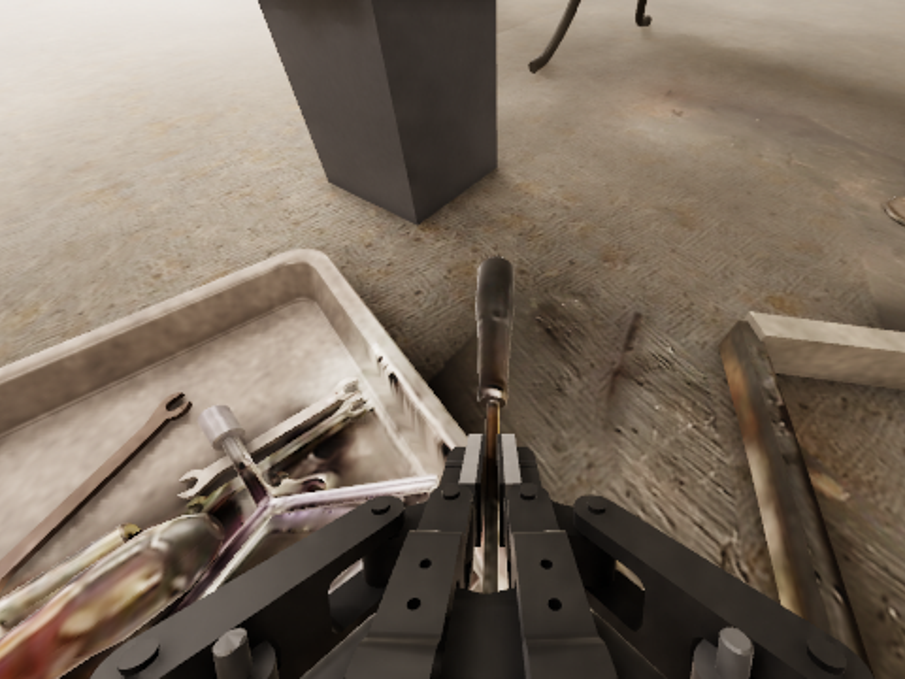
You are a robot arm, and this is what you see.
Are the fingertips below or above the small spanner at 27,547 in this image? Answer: Above
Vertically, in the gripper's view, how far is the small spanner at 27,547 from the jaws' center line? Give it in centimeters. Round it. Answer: Down: 8 cm
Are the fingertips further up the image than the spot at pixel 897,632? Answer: Yes
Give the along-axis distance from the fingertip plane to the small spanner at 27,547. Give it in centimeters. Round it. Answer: About 4 cm
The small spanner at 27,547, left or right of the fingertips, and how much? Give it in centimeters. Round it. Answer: Left: 25 cm
